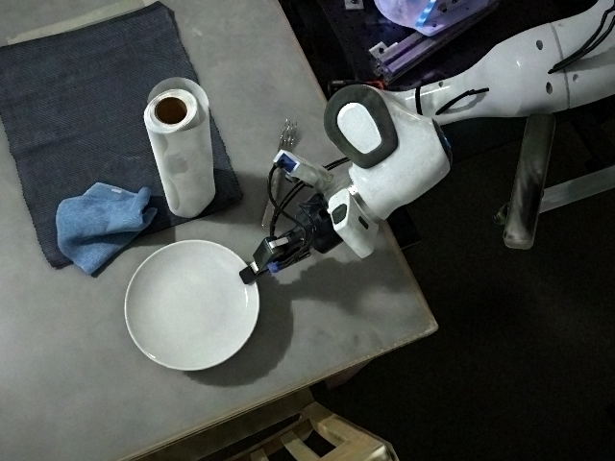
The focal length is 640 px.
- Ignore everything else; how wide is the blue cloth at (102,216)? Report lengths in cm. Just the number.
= 14.4
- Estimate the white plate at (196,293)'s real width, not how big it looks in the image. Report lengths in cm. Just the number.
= 19.6
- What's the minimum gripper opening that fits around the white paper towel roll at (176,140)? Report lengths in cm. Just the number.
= 8.3
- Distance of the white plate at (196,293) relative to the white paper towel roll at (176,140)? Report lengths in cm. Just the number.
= 25.7
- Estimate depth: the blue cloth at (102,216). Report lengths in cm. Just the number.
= 99.1
